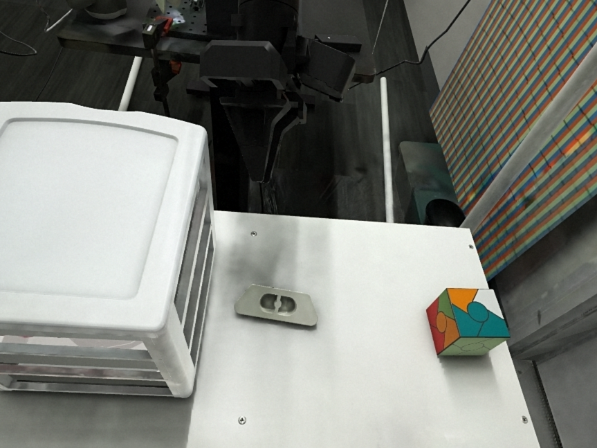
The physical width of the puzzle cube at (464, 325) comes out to 78 mm.
